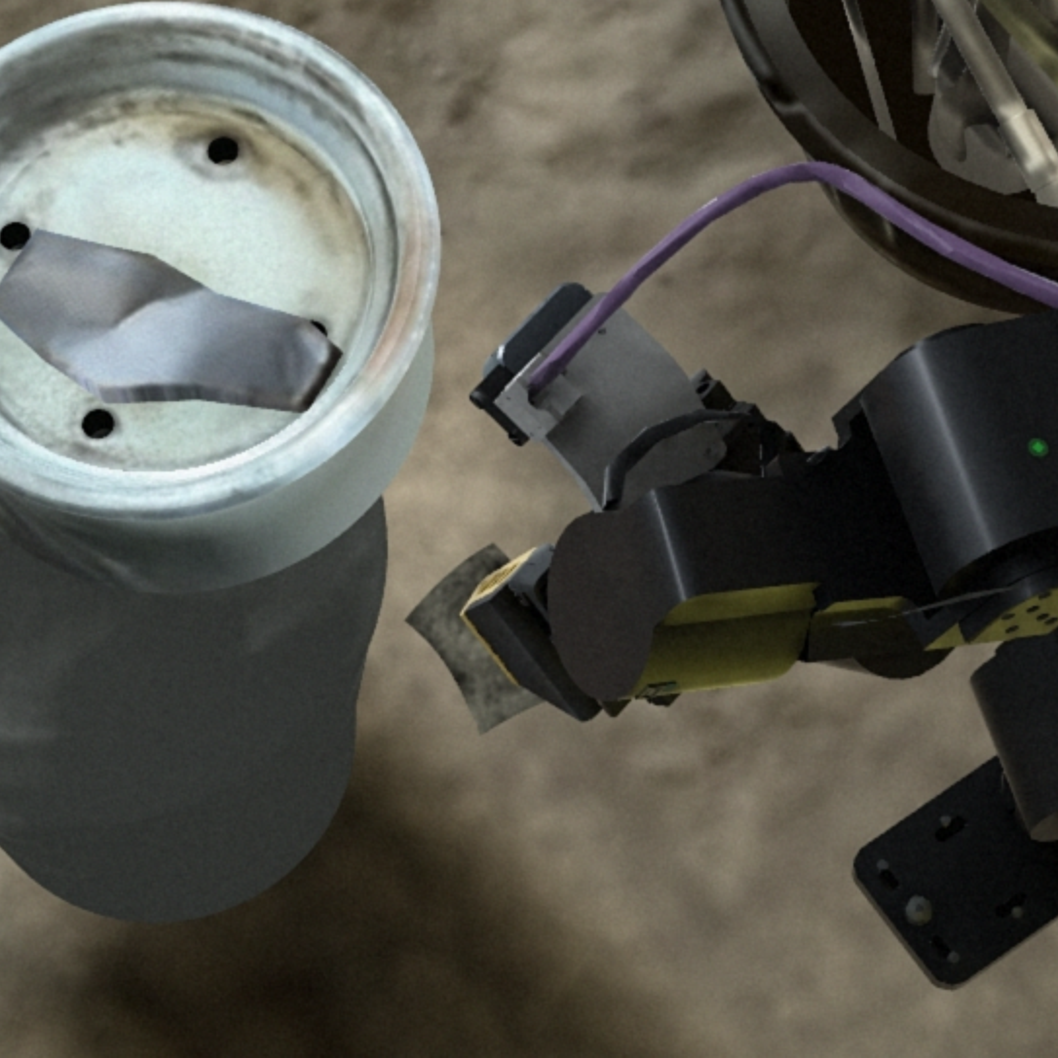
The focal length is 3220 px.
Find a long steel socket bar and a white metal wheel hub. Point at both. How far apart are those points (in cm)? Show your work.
Long steel socket bar: pixel (961, 16), depth: about 137.9 cm
White metal wheel hub: pixel (6, 156), depth: about 117.9 cm
Difference in the image plane: about 39.2 cm
Depth difference = 137.9 - 117.9 = 20.0 cm
Total distance = sqrt(difference in the image plane^2 + depth difference^2) = sqrt(39.2^2 + 20.0^2) = 44.0 cm
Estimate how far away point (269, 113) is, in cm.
118.2
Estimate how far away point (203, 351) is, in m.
1.144
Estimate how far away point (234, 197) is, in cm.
117.7
